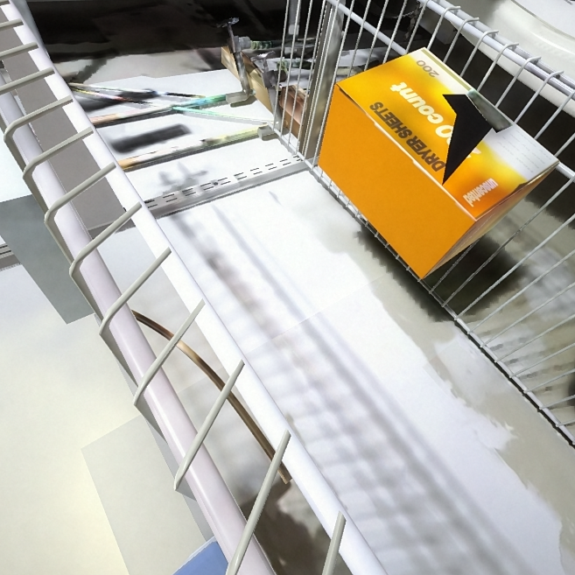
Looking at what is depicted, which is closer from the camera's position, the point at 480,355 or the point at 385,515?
the point at 385,515

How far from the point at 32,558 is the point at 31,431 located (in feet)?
0.375

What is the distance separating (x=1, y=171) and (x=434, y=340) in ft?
1.687

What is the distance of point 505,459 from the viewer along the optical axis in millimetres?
439

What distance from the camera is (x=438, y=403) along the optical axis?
18.42 inches

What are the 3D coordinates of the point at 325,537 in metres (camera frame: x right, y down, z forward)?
(0.040, 0.258, 0.372)

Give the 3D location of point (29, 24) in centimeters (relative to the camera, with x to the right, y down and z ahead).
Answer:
(-42.3, -43.5, 59.7)

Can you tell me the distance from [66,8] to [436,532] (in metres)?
1.301

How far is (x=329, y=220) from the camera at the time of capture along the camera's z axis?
2.059 feet

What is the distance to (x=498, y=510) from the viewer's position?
40.7cm

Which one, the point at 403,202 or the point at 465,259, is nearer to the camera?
the point at 403,202

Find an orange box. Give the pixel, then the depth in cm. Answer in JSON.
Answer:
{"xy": [441, 196], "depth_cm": 28.4}

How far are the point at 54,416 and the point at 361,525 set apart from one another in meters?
0.350

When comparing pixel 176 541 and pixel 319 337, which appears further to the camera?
pixel 319 337

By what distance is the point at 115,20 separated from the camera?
0.903 metres

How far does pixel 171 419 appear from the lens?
10.3 cm

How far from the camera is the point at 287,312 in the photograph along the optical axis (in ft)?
1.679

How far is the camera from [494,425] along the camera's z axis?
0.462 m
